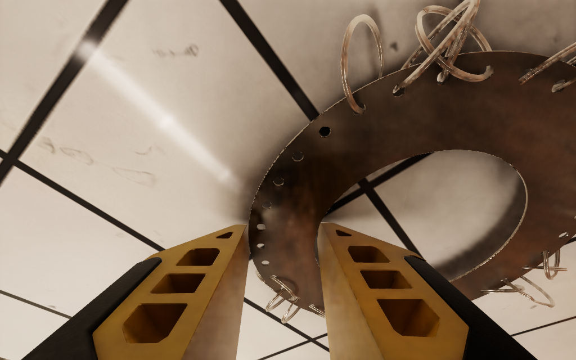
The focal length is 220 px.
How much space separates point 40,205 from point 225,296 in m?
0.099

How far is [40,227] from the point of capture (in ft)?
0.340

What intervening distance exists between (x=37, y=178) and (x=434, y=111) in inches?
5.78

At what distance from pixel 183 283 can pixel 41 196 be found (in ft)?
0.280

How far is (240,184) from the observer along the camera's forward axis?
0.094 meters

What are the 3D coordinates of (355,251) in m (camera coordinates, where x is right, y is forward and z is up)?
(0.023, 0.074, -0.024)

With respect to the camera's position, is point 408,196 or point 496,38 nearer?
point 496,38

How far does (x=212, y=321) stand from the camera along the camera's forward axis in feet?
0.170

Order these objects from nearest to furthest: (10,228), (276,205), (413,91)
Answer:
(413,91) < (276,205) < (10,228)

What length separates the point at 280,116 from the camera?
0.079m

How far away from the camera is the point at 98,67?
0.069 m

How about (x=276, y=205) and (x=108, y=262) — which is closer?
(x=276, y=205)

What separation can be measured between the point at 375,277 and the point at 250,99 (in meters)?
0.067

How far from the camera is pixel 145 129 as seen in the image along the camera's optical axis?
0.080 m

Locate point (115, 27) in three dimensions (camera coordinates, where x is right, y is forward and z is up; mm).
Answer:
(-50, 64, 44)

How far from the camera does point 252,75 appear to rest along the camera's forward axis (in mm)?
72

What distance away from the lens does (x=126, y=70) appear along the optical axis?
0.070m
